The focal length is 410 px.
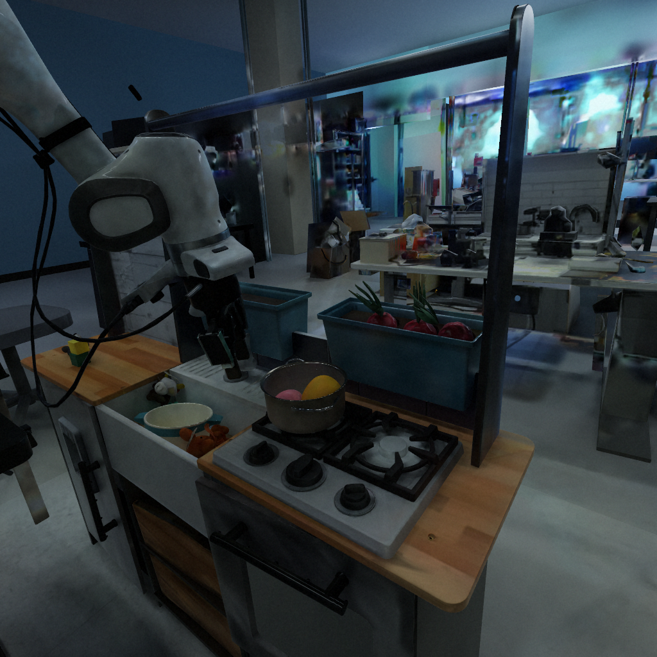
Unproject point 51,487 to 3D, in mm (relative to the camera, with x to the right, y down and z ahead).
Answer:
(-964, 555, 1426)

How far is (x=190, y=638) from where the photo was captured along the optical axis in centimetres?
91.8

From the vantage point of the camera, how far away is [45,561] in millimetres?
1138

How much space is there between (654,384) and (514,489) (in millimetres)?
1362

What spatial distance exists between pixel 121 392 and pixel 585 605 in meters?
1.130

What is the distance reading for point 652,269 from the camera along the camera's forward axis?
4.839ft

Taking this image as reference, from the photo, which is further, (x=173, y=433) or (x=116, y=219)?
(x=173, y=433)

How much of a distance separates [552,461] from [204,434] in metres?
1.217

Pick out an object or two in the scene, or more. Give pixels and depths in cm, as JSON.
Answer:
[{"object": "metal cooking pot", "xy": [296, 376], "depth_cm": 66.8}, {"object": "grey cabinet door", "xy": [101, 500], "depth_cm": 95.7}, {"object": "stove knob", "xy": [298, 471], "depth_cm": 50.4}]

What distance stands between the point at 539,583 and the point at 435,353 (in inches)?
31.78

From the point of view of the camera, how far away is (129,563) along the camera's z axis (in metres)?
0.964

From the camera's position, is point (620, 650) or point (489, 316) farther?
point (620, 650)

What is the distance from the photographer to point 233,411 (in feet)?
2.623

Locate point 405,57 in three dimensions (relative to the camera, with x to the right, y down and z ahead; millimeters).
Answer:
(91, -321, 485)

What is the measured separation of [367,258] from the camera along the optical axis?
1838mm

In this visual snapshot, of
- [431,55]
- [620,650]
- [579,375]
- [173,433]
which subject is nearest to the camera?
[431,55]

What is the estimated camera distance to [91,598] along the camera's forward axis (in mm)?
1023

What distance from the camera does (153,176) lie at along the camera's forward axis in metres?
0.489
